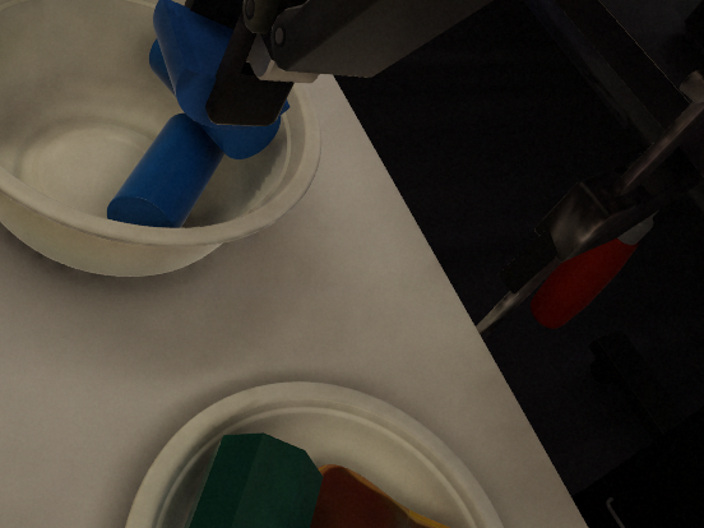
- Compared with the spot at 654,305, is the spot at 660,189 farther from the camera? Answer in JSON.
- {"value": false}
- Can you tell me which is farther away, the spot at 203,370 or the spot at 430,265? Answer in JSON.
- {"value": "spot at 430,265"}
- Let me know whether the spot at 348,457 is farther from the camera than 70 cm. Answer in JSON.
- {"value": false}
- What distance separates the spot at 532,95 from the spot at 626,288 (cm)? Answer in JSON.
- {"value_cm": 56.8}
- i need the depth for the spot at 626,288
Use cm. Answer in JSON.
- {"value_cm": 173.7}
